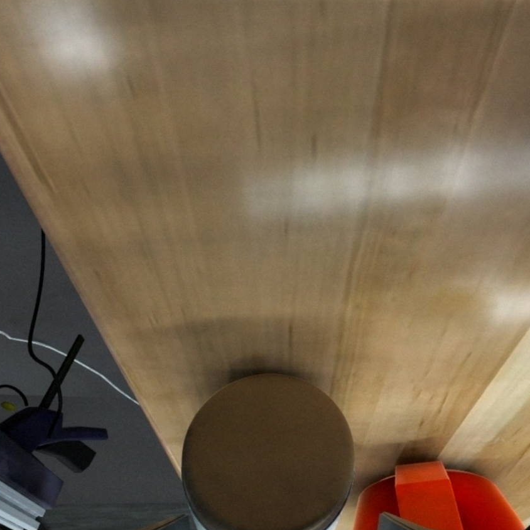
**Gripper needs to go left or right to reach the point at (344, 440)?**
right

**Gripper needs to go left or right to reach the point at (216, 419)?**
left

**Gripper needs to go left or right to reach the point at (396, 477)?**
right

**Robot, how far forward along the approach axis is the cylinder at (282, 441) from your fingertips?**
roughly 1.1 centimeters

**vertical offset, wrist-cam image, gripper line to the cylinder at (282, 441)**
up: 3.1 centimeters

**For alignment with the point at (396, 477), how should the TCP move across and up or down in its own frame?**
right: 6.4 centimeters and down: 4.4 centimeters

